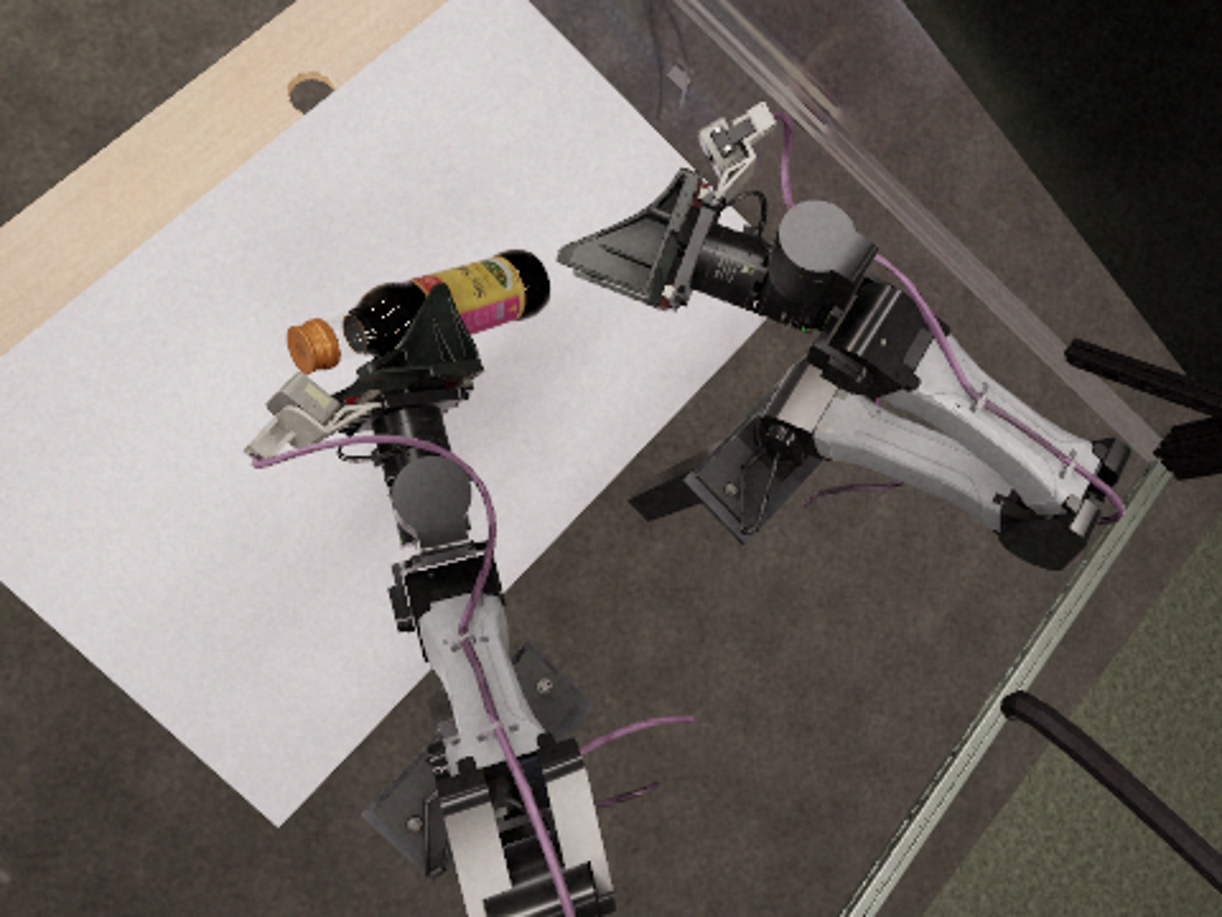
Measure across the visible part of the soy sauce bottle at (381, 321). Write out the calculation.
Physical size ~ 23.8 cm
Edges: (288, 347), (549, 275)
Size in pixels = sqrt((549 - 288)**2 + (347 - 275)**2) = 271 px
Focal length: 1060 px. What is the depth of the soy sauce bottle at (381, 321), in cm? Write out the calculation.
Distance from the camera = focal length * physical size / size in pixels = 1060 * 23.8 / 271 = 93.1 cm
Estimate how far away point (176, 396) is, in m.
1.03
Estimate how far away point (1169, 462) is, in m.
2.08
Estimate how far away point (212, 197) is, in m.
1.06
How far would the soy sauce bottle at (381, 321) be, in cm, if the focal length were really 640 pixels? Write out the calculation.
Distance from the camera = focal length * physical size / size in pixels = 640 * 23.8 / 271 = 56.2 cm
